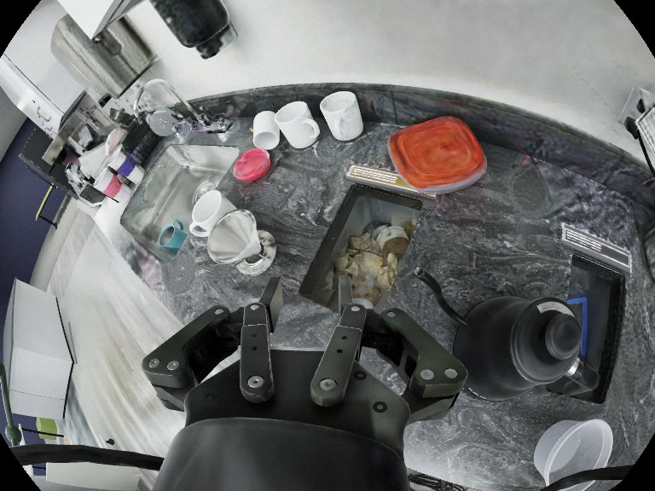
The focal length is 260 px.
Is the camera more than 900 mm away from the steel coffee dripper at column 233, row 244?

No.

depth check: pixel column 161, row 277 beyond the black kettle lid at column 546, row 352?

Yes.

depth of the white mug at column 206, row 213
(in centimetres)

It's 52.4 cm away.

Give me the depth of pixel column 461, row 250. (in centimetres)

It's 38.1 cm away.

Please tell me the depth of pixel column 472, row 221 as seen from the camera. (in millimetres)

Roughly 394 mm.

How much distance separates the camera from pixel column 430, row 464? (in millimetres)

That's 261 mm.

